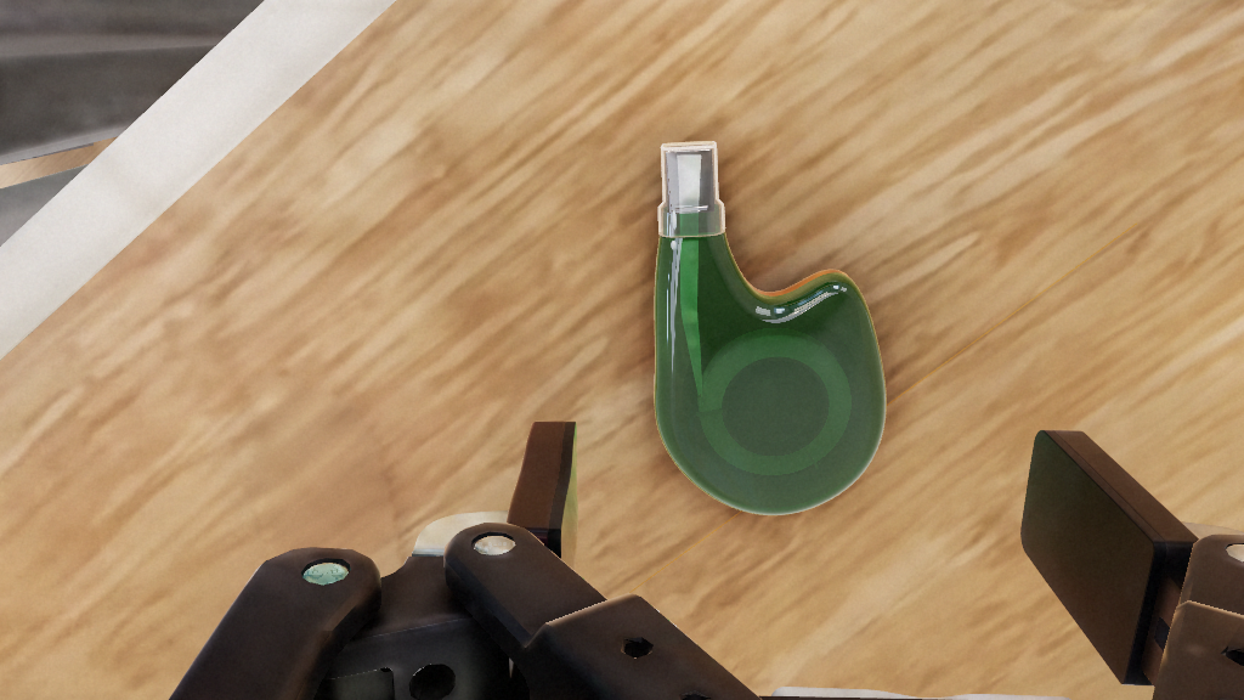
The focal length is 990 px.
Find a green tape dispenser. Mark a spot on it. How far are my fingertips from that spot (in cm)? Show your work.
Where the fingertips would meet: at (791, 458), depth ≈ 17.1 cm
Green tape dispenser: at (782, 387), depth ≈ 21.1 cm
Ahead = object depth - fingertip depth = 21.1 - 17.1 = 4.0 cm
Right of the fingertips ≈ 0.5 cm
Down from the fingertips ≈ -1.1 cm
Straight-line distance = sqrt(ahead^2 + right^2 + down^2) = sqrt(4.0^2 + 0.5^2 + (-1.1)^2) = 4.2 cm
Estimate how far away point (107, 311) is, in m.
0.227
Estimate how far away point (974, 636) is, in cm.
25.2
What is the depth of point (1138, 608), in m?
0.127
